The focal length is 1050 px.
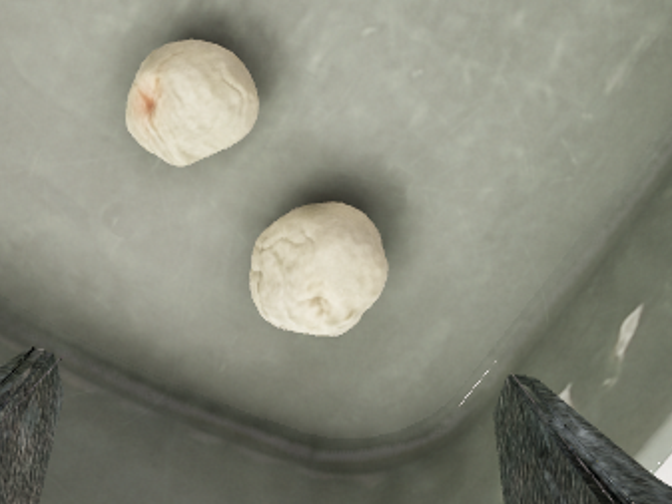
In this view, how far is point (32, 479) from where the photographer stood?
13.7 centimetres

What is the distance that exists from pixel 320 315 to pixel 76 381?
0.08 metres

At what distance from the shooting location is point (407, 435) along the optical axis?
292 millimetres

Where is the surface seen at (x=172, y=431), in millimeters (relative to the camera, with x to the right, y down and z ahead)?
(-44, 49, 282)

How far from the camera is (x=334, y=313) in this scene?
0.25 meters

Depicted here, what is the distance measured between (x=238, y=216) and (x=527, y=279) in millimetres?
78

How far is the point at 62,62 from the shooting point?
0.26 meters

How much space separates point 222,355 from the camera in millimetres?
286

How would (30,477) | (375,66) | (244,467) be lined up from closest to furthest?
(30,477) → (375,66) → (244,467)

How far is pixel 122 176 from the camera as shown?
0.27 metres

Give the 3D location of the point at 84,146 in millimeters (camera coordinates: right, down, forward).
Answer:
(-65, -27, 268)

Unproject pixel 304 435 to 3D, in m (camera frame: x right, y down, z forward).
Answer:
(-0.009, 0.052, 0.293)

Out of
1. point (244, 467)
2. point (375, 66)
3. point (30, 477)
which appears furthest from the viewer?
point (244, 467)

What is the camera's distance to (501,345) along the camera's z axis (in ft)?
0.93

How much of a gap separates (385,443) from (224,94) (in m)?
0.11

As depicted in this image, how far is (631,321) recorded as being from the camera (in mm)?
248

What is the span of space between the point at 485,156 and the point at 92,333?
11.6cm

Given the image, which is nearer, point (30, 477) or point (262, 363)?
point (30, 477)

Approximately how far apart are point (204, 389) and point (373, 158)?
80mm

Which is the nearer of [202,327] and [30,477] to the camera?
[30,477]

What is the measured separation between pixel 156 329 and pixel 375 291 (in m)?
0.07

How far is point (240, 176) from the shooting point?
0.27 meters

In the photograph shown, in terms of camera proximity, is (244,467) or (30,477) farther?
(244,467)
